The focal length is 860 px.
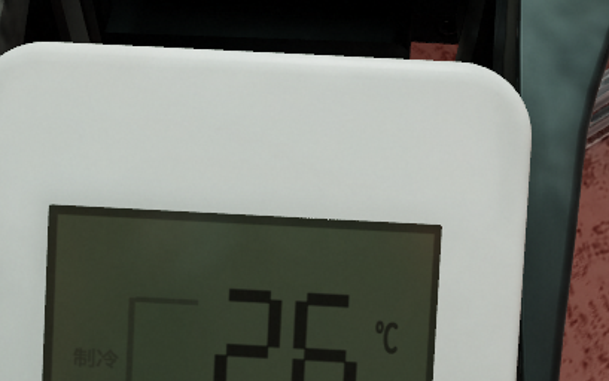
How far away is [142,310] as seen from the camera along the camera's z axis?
0.081 m

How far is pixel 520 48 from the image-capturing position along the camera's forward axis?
0.093 metres

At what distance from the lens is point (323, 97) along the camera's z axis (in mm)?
81

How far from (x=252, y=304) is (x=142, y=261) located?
1.1cm

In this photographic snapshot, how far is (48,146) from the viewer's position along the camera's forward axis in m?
0.081

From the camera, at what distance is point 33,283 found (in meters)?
0.081

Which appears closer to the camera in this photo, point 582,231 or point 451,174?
point 451,174

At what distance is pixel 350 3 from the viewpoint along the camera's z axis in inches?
5.75

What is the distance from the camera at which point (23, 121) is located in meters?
0.081

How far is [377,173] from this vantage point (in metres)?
0.081

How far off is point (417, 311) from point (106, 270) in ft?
0.098

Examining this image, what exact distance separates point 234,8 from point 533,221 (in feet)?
0.255

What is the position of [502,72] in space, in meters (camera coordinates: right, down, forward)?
(0.022, -0.013, 0.094)

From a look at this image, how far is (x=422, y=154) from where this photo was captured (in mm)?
81

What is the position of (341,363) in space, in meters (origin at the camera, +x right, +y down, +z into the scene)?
(0.004, 0.016, 0.081)

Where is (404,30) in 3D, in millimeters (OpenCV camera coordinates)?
(17, -27, 146)

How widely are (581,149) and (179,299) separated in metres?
0.045

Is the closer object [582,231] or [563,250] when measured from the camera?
[563,250]

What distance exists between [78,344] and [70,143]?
0.063 feet

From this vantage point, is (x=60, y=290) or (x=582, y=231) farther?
(x=582, y=231)
